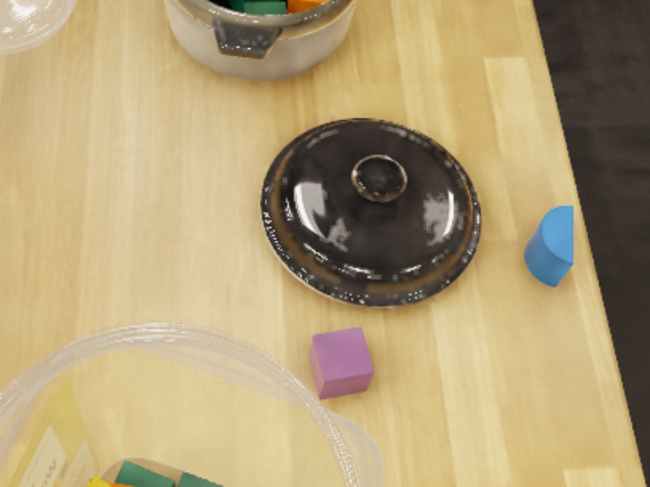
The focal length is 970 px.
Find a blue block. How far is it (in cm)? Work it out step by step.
Pixel: (545, 257)
Opposite edges: (548, 211), (548, 285)
Size in the image = 285 − 211 = 74 px
Real size ≈ 4.1 cm
Depth = focal length × real size / size in the image = 970 × 4.1 / 74 = 53.7 cm
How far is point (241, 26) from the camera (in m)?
0.55
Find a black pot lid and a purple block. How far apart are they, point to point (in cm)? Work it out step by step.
Black pot lid: at (356, 233), depth ≈ 51.4 cm
Purple block: at (329, 358), depth ≈ 47.4 cm
Offset in the image plane ≈ 6.4 cm
Depth offset = 51.4 − 47.4 = 4.0 cm
Distance = √(offset in the image plane² + depth offset²) = √(6.4² + 4.0²) = 7.5 cm
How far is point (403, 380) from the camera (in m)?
0.50
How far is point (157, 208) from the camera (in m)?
0.54
